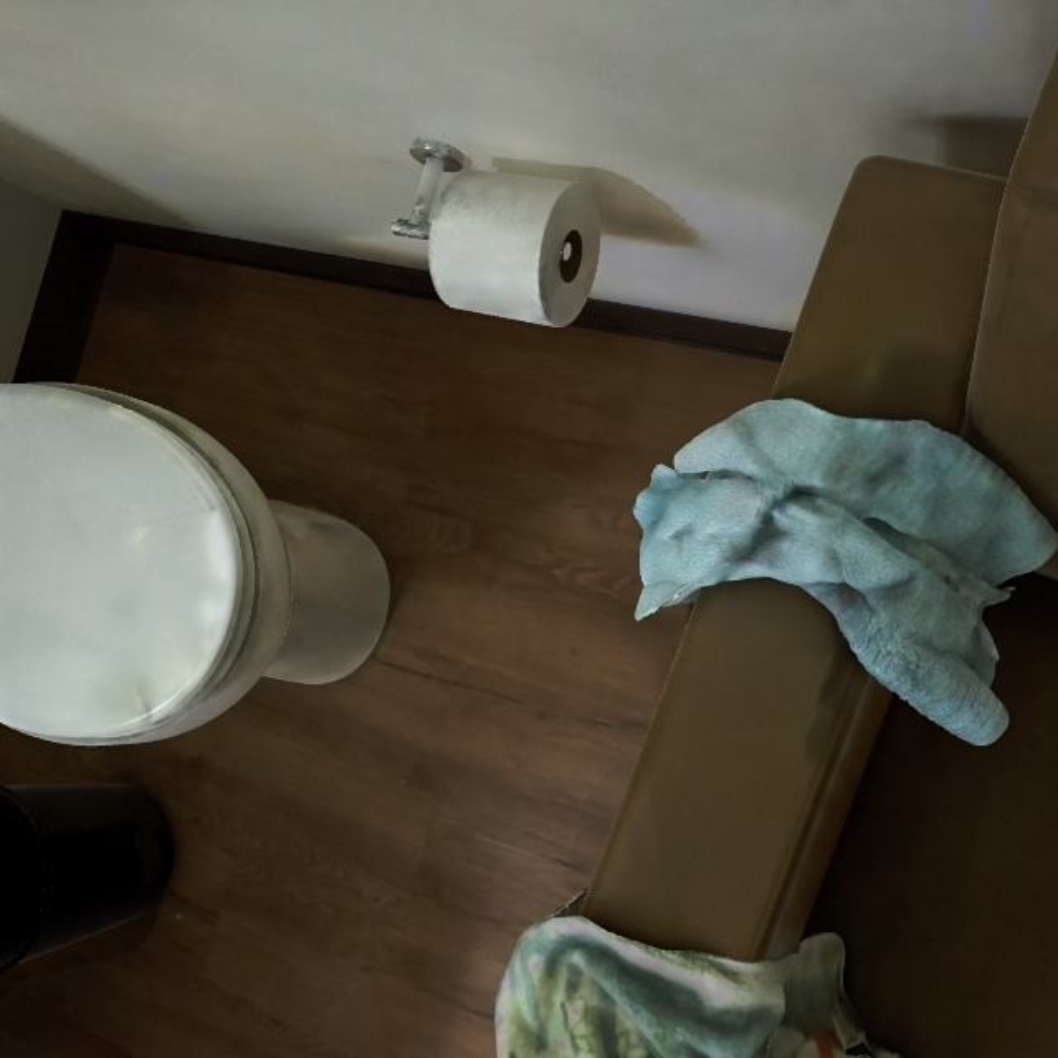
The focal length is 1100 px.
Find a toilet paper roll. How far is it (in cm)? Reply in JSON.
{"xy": [503, 252], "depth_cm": 88.7}
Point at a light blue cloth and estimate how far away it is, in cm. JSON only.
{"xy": [921, 586], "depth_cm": 55.2}
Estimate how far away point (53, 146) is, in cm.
132.9
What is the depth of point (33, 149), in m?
1.37
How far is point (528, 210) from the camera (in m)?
0.88
